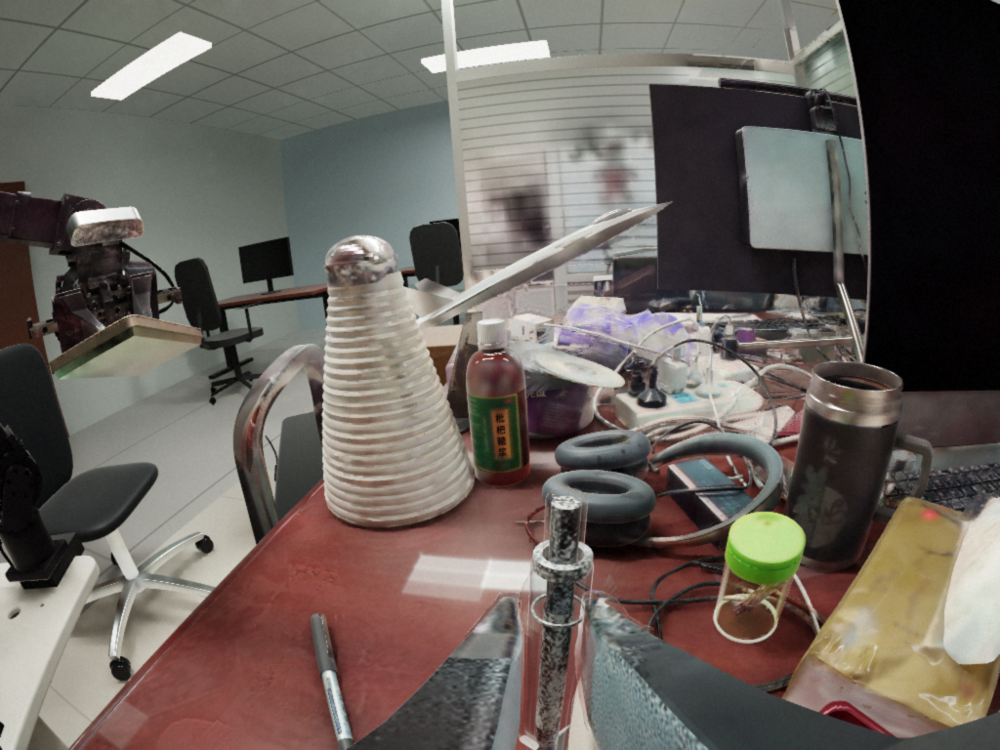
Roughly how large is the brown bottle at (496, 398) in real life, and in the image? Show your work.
Physical size ≈ 14.2 cm
Edge pixels: (493, 349), (503, 486)
Size in the image = √((503 - 493)² + (486 - 349)²) = 137 px
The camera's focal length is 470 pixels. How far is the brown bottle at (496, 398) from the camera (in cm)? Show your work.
Distance = focal length × physical size / size in the image = 470 × 14.2 / 137 = 48.7 cm
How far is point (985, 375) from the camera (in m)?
0.26
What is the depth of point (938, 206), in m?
0.25
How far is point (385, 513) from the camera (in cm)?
41.6
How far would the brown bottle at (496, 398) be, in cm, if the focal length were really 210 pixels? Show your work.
Distance = focal length × physical size / size in the image = 210 × 14.2 / 137 = 21.8 cm
